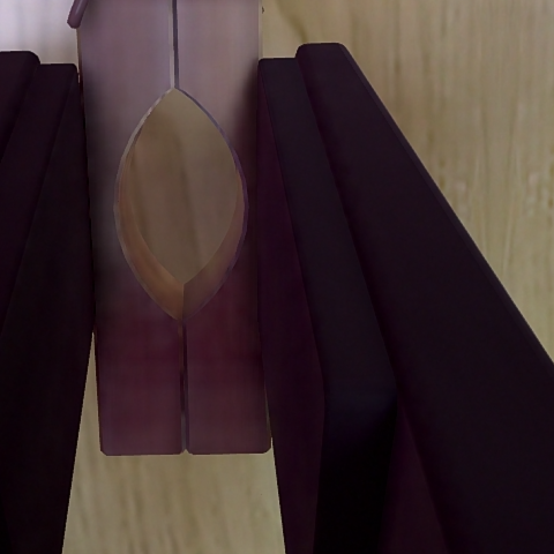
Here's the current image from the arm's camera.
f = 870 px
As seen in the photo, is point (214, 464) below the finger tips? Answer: yes
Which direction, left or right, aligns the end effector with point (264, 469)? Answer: right
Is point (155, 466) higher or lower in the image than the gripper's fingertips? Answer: lower
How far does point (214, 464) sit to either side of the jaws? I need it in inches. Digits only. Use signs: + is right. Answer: +0.4
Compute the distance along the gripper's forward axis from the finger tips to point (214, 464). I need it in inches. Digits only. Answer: 5.2
